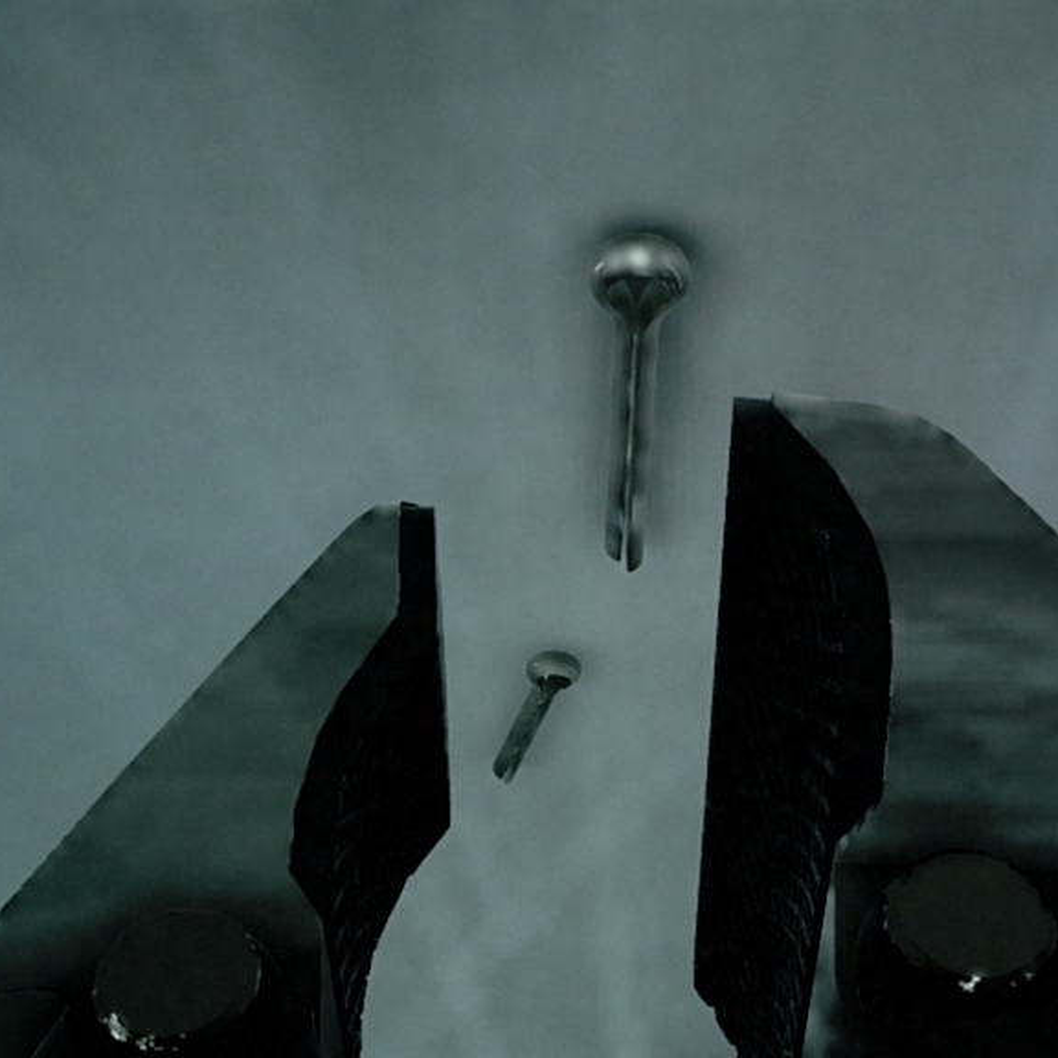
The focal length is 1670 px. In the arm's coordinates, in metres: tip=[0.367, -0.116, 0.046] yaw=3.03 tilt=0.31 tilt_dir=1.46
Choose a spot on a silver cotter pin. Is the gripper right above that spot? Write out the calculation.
Silver cotter pin: pixel (607, 289)
Spot straight below the gripper: (584, 282)
Offset right in the picture ≈ 0.002 m
Offset up in the picture ≈ 0.004 m
Picture right, in the arm's axes = (cos(yaw), sin(yaw)) = (cos(3.03), sin(3.03)) = (-0.994, 0.111)
Picture up, in the arm's axes = (-sin(yaw), cos(yaw)) = (-0.111, -0.994)
Move = offset right * picture right + offset up * picture up = 0.002 * (-0.994, 0.111) + 0.004 * (-0.111, -0.994) = (-0.002, -0.004) m
Target = tip + move = (0.367, -0.116) + (-0.002, -0.004) = (0.365, -0.120) m
Length of the move = sqrt((-0.002)^2 + (-0.004)^2) = 0.004 m
Lined up (within 0.02 m)? 0.004 < 0.02, so yes
